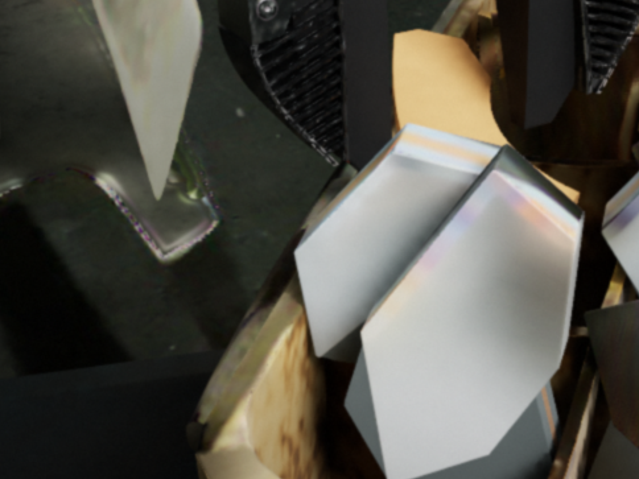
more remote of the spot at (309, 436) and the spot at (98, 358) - The spot at (98, 358).
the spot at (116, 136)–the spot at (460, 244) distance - 96.5 cm.
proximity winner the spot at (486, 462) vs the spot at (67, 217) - The spot at (486, 462).
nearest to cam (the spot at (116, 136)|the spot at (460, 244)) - The spot at (460, 244).
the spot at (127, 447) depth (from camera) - 54.7 cm.
